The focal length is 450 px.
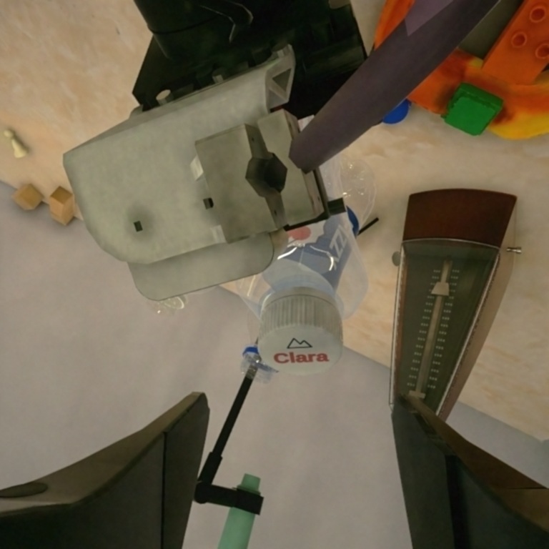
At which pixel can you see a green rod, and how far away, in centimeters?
(238, 498), 41.6 centimeters

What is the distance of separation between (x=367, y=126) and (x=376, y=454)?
2.283 ft

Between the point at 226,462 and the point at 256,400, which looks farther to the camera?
the point at 256,400

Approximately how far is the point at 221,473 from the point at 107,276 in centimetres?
35.7

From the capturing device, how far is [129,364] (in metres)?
0.674

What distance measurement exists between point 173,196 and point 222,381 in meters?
0.607

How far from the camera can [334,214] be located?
0.122 metres

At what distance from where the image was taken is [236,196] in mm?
82

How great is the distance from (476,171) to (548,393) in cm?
39.6

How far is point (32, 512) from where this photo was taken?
0.054 m

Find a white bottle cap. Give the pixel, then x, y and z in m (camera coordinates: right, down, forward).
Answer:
(292, 336), at (0.006, 0.021, 0.151)

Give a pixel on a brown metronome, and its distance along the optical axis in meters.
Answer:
[461,206], 0.391 meters

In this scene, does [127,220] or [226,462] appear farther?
[226,462]

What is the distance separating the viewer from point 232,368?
699 millimetres

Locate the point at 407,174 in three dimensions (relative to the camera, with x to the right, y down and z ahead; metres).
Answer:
(0.123, -0.093, 0.414)

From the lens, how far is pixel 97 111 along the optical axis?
524 millimetres

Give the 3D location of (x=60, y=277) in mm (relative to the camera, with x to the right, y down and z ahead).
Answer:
(-344, 5, 719)

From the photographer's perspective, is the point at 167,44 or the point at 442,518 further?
the point at 167,44

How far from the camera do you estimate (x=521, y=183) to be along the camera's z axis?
14.71 inches

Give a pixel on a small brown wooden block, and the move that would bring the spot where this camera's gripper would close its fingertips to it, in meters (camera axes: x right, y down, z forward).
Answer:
[29, 196], offset (-0.412, -0.163, 0.601)

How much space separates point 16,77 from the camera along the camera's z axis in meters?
0.534
